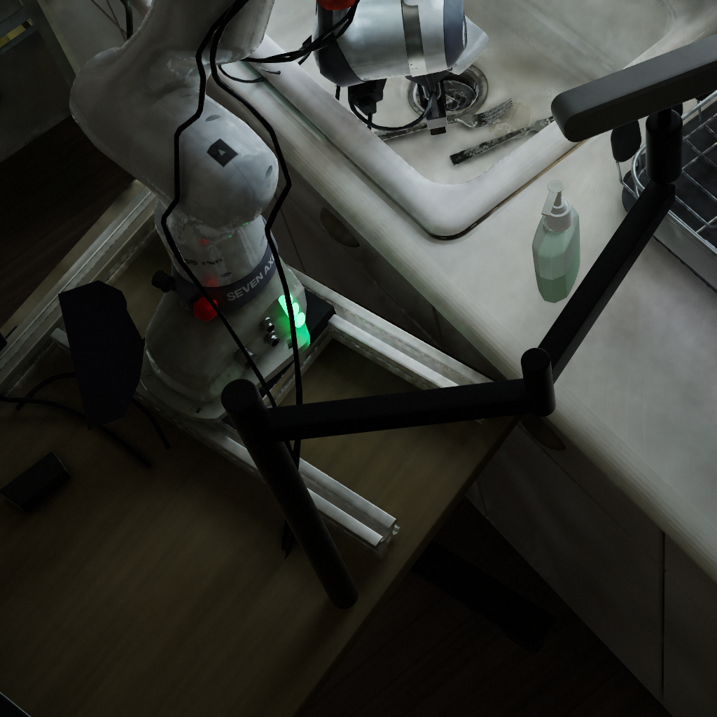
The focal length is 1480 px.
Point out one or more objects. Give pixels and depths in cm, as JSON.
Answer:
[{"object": "small fork", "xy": [497, 141], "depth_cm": 201.3}, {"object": "small box", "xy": [25, 491], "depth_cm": 174.0}, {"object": "large fork", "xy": [473, 120], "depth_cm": 205.3}]

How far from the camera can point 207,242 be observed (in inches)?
60.66

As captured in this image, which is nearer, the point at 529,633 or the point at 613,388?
the point at 613,388

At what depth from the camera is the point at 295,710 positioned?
1.577 meters

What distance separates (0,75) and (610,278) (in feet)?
6.272

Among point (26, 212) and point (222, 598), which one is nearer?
point (222, 598)

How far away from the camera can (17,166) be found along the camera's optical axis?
3118 millimetres

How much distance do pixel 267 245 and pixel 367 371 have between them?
0.219m

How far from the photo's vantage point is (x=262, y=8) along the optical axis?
1389mm

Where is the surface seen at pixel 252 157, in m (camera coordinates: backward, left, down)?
(-1.409, 0.101, -0.192)

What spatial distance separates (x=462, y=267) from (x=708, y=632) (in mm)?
520

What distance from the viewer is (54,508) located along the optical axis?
1.748 metres

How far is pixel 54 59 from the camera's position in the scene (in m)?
2.944

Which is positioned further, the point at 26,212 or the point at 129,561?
the point at 26,212

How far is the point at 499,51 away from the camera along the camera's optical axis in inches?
82.97

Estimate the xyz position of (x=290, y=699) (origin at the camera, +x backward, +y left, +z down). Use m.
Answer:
(-1.583, 0.073, 0.366)

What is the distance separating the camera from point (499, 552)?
98.69 inches

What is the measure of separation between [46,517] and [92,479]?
0.069 metres
